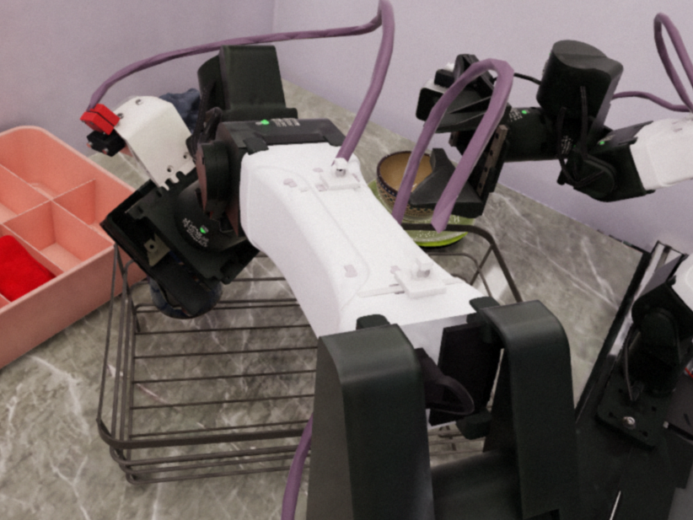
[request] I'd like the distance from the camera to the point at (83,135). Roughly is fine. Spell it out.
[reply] one hundred centimetres
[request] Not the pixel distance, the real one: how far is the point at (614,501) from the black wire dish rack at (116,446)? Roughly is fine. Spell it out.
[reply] forty-eight centimetres
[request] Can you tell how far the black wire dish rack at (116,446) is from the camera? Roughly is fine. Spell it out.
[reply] fifty-eight centimetres
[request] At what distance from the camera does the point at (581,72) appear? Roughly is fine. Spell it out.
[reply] sixty-nine centimetres
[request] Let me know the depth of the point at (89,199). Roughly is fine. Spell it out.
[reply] eighty-eight centimetres
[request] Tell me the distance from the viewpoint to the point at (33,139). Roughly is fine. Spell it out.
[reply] ninety-one centimetres
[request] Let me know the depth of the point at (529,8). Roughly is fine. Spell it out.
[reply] one hundred centimetres
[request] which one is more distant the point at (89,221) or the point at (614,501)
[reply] the point at (89,221)
